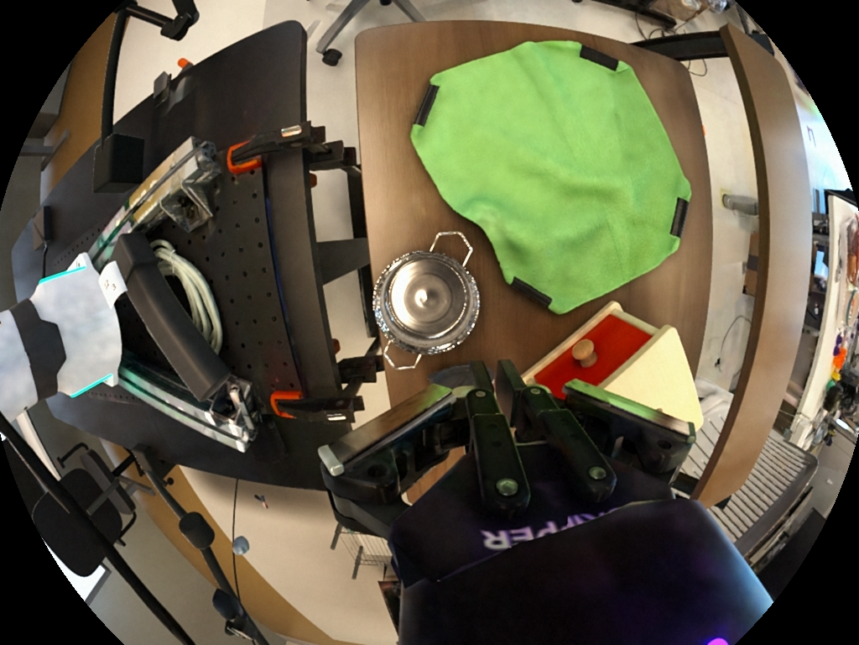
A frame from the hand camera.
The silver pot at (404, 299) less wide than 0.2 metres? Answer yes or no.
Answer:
Yes
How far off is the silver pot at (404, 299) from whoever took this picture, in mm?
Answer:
312 millimetres
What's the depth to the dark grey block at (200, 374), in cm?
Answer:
24.1 centimetres
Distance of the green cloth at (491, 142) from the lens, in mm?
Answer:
258 millimetres
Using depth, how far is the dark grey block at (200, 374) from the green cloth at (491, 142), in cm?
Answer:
36.6 centimetres
